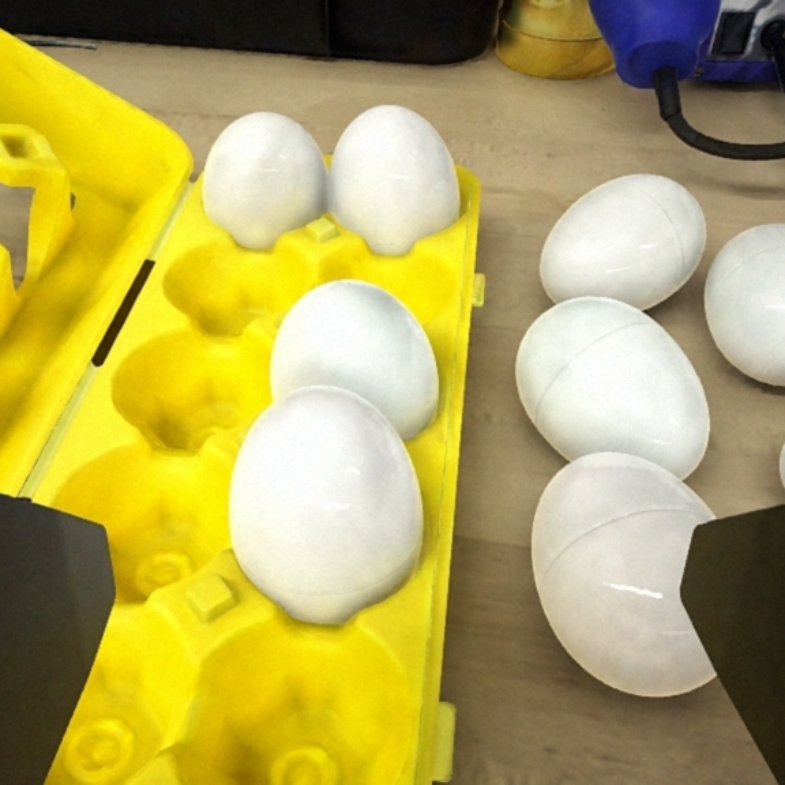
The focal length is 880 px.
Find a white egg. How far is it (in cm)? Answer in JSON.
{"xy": [293, 525], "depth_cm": 18.1}
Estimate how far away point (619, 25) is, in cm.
35.1
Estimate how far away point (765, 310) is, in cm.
25.7
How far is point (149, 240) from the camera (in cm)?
28.9
